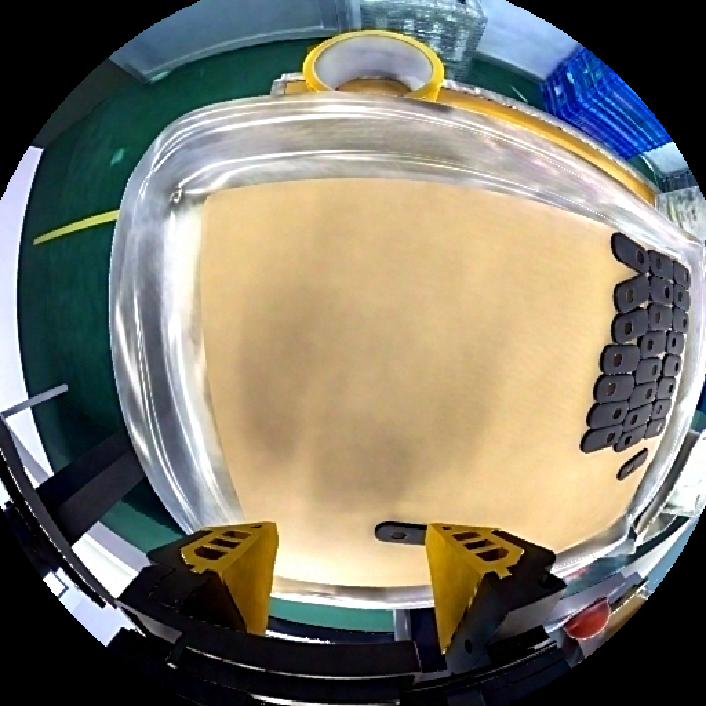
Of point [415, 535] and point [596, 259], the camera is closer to point [596, 259].
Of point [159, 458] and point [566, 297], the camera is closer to point [566, 297].
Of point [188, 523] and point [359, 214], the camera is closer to point [359, 214].
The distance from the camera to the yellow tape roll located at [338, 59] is 11.0 cm.
